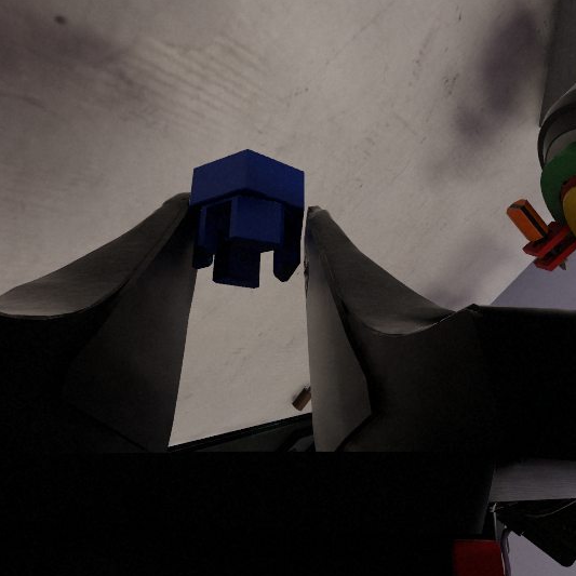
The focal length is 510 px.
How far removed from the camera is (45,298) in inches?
2.82

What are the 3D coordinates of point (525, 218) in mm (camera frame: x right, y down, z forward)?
(144, -42, 312)

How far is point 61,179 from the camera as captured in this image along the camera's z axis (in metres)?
0.191

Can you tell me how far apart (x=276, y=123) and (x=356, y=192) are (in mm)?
106

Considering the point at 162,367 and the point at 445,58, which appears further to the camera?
the point at 445,58

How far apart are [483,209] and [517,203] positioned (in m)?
0.199

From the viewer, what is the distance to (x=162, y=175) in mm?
221

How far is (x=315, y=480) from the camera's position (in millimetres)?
30

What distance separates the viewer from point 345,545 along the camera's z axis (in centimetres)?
2.9

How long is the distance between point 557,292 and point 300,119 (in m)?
0.764

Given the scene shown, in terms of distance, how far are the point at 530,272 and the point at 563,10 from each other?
25.04 inches

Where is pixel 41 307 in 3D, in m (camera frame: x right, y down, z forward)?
(-0.032, 0.003, 0.066)

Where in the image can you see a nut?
(252, 200)

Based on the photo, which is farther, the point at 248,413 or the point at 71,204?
the point at 248,413

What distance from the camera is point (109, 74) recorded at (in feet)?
0.570

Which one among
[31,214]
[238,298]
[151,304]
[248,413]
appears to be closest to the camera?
[151,304]

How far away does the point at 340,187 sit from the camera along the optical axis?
317 mm

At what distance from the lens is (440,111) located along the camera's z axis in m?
0.328
